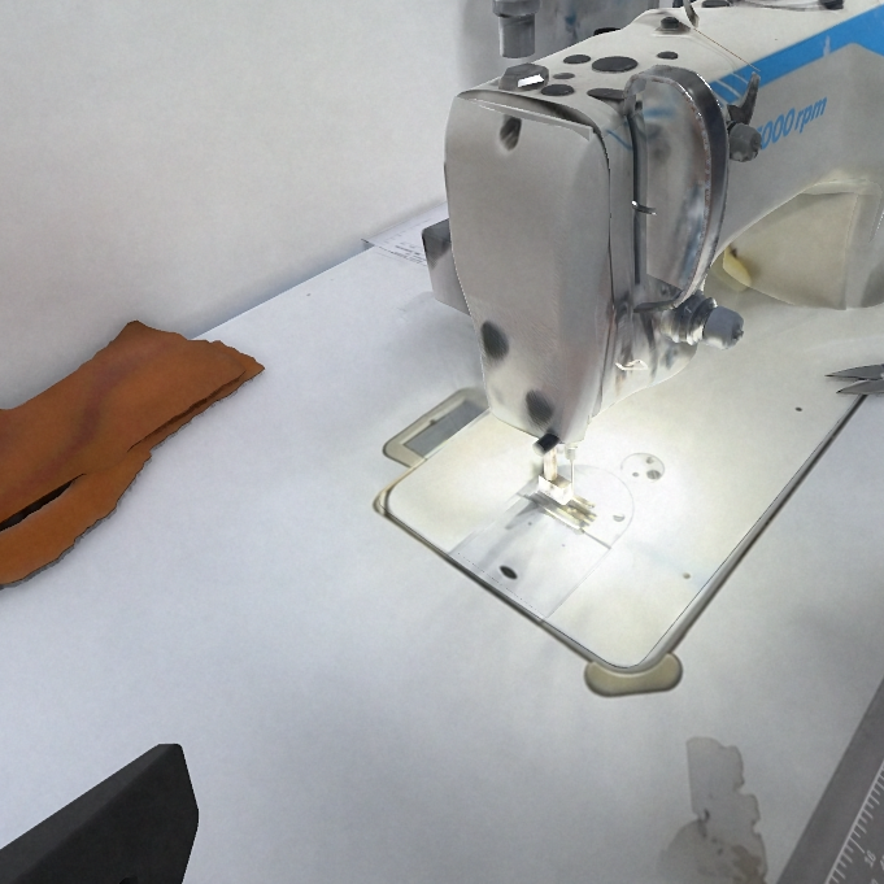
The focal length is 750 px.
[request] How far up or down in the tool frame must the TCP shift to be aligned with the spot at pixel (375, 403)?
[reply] down 3.3 inches
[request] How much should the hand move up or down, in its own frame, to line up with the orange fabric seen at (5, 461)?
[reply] down 3.8 inches
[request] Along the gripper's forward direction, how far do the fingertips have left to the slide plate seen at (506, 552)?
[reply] ~9.8 inches
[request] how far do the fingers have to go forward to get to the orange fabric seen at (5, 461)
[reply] ~12.2 inches
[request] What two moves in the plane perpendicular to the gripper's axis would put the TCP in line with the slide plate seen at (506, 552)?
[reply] left 0.5 inches, down 4.8 inches
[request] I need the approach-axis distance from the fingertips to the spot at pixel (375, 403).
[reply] ~14.5 inches
